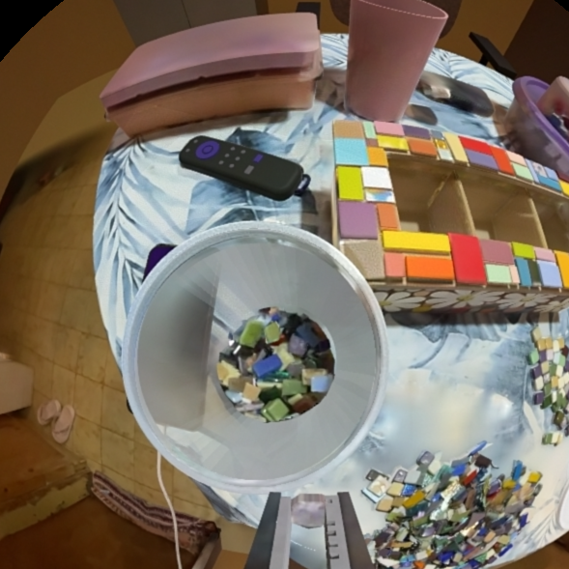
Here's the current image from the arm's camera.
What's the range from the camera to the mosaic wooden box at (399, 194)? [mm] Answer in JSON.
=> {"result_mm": 230}
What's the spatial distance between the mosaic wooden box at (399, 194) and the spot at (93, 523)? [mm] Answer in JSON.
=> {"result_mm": 1478}
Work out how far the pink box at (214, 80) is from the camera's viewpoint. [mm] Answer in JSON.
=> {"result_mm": 238}
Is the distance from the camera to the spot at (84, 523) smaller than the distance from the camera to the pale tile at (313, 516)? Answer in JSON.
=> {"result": false}
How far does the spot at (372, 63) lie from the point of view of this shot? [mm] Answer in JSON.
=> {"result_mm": 192}
